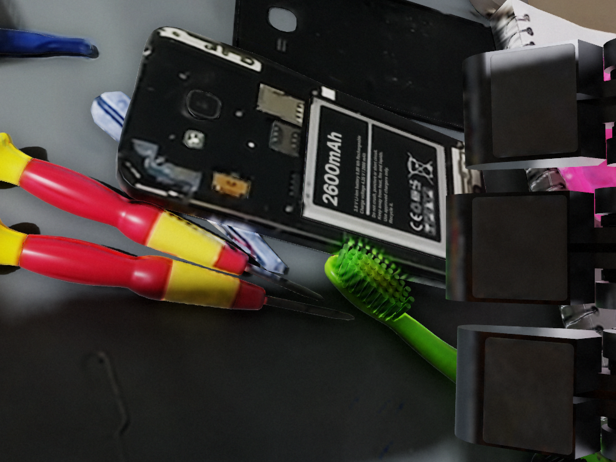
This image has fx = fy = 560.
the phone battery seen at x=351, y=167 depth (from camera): 21.8 cm
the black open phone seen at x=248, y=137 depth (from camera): 20.5 cm
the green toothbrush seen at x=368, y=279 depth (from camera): 19.5 cm
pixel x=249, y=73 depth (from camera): 21.7 cm
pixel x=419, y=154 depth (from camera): 23.5 cm
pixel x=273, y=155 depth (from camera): 20.6 cm
